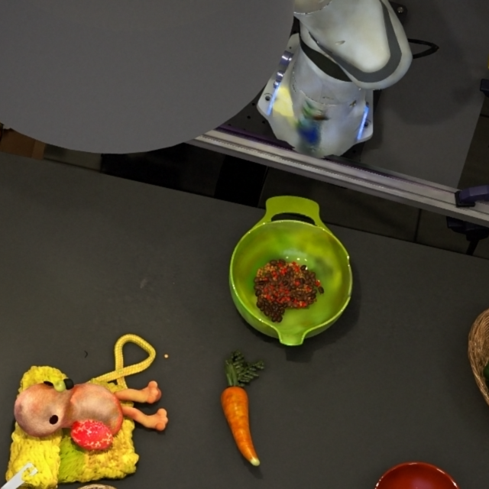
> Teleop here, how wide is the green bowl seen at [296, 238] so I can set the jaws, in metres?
0.19 metres
